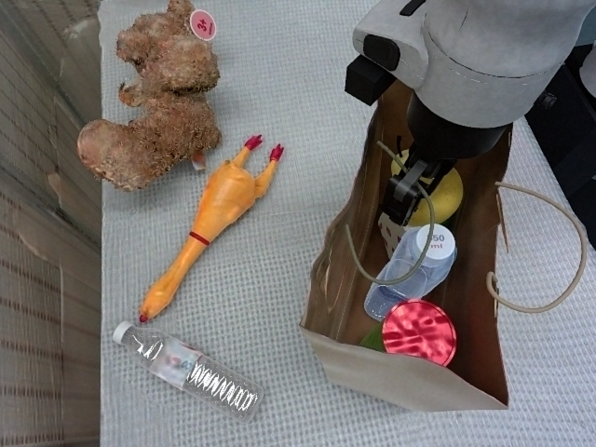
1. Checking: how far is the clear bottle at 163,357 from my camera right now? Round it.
The depth is 51cm.
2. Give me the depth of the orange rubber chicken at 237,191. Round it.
Depth: 61cm.
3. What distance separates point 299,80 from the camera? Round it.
76cm, roughly.
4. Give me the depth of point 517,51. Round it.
I'd say 22cm.
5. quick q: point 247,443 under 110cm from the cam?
yep
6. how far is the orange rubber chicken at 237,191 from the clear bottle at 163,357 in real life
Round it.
24cm
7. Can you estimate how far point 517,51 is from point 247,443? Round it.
About 50cm apart.
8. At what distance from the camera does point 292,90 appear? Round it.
Point 292,90 sits about 75cm away.
